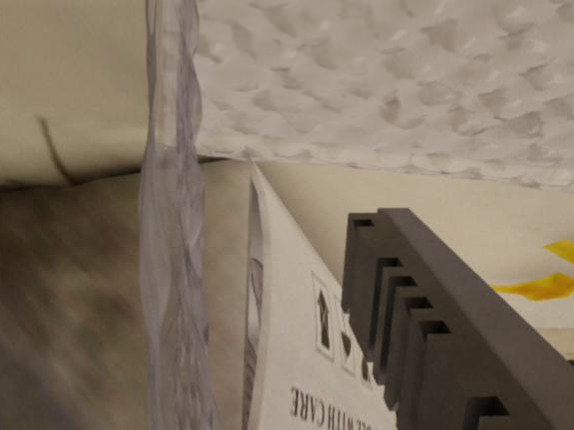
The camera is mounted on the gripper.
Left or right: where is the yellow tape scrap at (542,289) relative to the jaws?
right

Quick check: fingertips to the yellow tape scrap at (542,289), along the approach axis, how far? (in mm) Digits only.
140

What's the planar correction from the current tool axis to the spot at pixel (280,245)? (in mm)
28 to the right and 39 down

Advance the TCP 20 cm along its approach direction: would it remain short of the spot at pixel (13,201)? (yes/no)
no

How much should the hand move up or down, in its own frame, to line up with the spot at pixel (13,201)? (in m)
0.043 down

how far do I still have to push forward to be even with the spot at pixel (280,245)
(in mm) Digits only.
92

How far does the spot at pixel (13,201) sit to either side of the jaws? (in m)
0.052 to the left

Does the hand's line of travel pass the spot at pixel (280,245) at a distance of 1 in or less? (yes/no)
no

